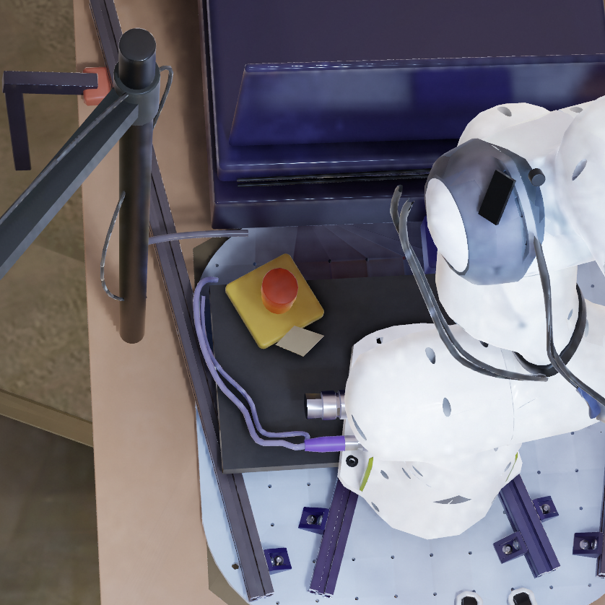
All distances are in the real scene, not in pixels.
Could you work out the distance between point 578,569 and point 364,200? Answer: About 0.44 m
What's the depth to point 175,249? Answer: About 2.09 m
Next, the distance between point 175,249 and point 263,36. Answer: About 0.24 m
